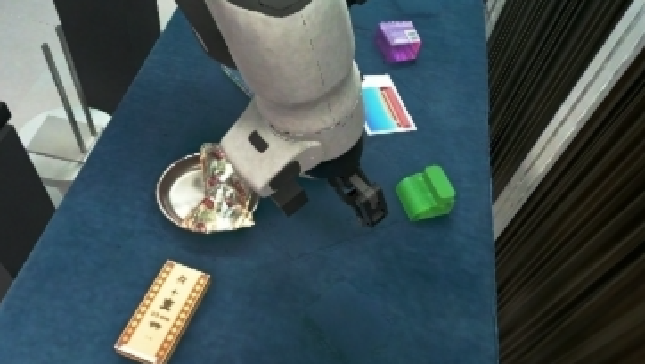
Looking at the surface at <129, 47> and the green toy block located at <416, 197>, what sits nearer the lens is the green toy block located at <416, 197>.
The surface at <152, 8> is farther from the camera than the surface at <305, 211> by 41 centimeters.
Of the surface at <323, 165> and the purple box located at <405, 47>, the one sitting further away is the purple box located at <405, 47>.
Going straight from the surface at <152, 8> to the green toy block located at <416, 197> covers 75 centimeters.
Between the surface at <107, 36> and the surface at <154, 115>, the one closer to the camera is the surface at <154, 115>.
